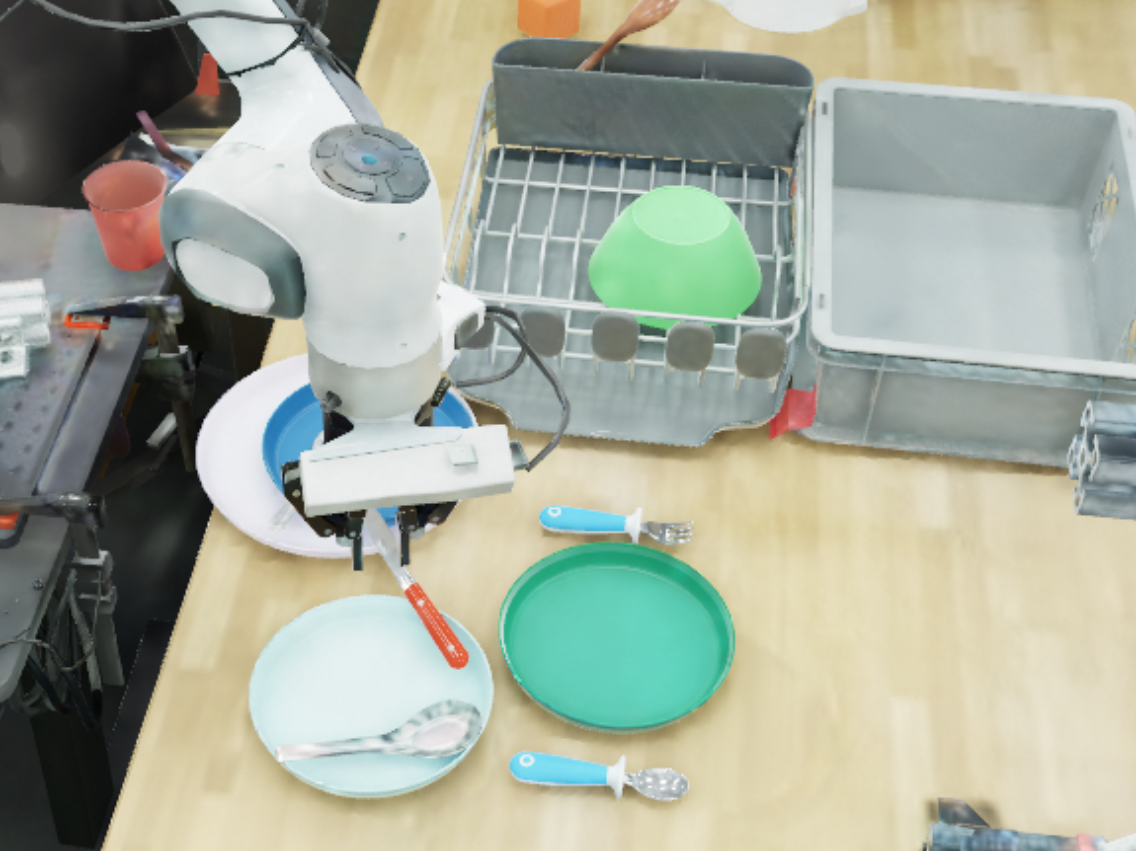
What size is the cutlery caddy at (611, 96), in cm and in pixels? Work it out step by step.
Real size ≈ 29.6 cm
Edge pixels: (494, 87), (805, 112)
Apparent size = √((805 − 494)² + (112 − 87)²) = 312 px
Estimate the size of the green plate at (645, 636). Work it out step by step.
Real size ≈ 18.3 cm
Edge pixels: (499, 638), (734, 638)
Apparent size = 734 − 499 = 235 px
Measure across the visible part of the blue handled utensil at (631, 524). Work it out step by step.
Real size ≈ 12.8 cm
Edge pixels: (539, 518), (693, 529)
Apparent size = √((693 − 539)² + (529 − 518)²) = 154 px
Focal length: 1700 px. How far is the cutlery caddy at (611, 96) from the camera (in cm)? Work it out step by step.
Distance = focal length × real size / apparent size = 1700 × 29.6 / 312 = 161.3 cm
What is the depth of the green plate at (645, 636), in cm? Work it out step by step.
Distance = focal length × real size / apparent size = 1700 × 18.3 / 235 = 132.4 cm
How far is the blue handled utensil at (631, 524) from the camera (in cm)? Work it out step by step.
Distance = focal length × real size / apparent size = 1700 × 12.8 / 154 = 141.3 cm
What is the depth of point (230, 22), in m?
1.06
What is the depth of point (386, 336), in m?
1.05
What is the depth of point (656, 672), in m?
1.32
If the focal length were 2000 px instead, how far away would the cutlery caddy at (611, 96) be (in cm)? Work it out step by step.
Distance = focal length × real size / apparent size = 2000 × 29.6 / 312 = 189.7 cm
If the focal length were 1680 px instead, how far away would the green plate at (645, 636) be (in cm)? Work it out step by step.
Distance = focal length × real size / apparent size = 1680 × 18.3 / 235 = 130.8 cm
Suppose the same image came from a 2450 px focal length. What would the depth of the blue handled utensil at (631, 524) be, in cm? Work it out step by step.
Distance = focal length × real size / apparent size = 2450 × 12.8 / 154 = 203.6 cm
